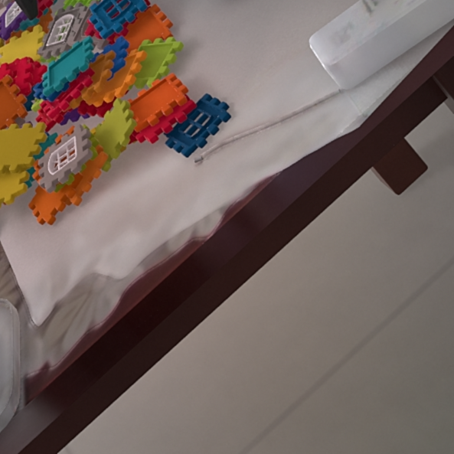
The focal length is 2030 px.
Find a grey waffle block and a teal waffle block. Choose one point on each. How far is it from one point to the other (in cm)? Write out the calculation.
Grey waffle block: pixel (71, 14), depth ~ 190.0 cm
Teal waffle block: pixel (67, 72), depth ~ 177.3 cm
Offset in the image plane ~ 6.0 cm
Depth offset = 190.0 - 177.3 = 12.7 cm
Straight-line distance = sqrt(offset in the image plane**2 + depth offset**2) = sqrt(6.0**2 + 12.7**2) = 14.0 cm
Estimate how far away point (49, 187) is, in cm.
168.3
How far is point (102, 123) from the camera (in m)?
1.752
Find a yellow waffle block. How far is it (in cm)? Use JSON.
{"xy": [10, 151], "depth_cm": 176.0}
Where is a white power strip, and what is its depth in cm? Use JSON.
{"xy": [380, 34], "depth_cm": 152.6}
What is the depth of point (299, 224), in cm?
164.2
